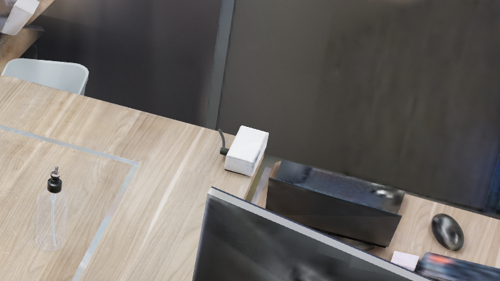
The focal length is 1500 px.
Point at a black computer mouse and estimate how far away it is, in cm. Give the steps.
Pixel: (441, 231)
Opposite edges: (438, 242), (457, 222)
Apparent size = sqrt((457 - 438)^2 + (242 - 222)^2) = 28 px
Physical size ≈ 6.7 cm
Distance = focal length * physical size / apparent size = 1500 * 6.7 / 28 = 358.9 cm
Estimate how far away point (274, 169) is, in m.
3.72
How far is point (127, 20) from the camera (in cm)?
505.9
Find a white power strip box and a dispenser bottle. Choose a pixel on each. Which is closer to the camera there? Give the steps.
White power strip box: pixel (244, 157), depth ≈ 360.4 cm
Dispenser bottle: pixel (56, 228), depth ≈ 327.5 cm
Compare the depths: 327.5 < 360.4
Closer: dispenser bottle
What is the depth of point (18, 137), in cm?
365.8
